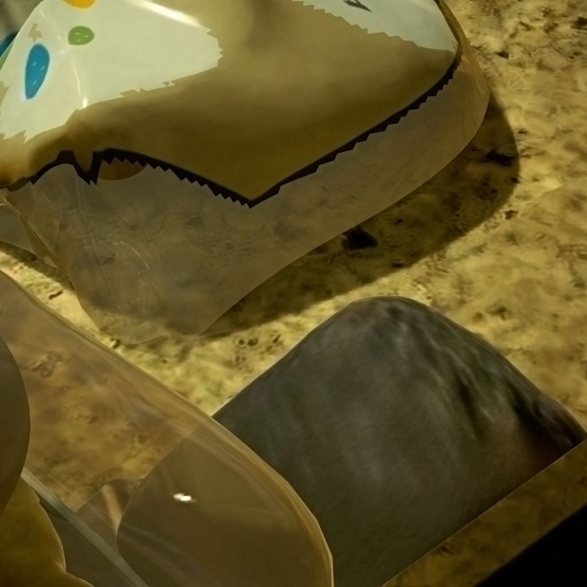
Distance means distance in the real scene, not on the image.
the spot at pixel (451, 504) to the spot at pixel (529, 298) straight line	21.1 centimetres.
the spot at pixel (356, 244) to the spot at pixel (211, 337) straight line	8.6 centimetres.
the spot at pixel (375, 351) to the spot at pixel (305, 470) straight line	4.9 centimetres.
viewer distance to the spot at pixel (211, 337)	86.0 centimetres.
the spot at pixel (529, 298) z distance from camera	87.1 centimetres.
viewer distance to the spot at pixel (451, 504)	67.8 centimetres.
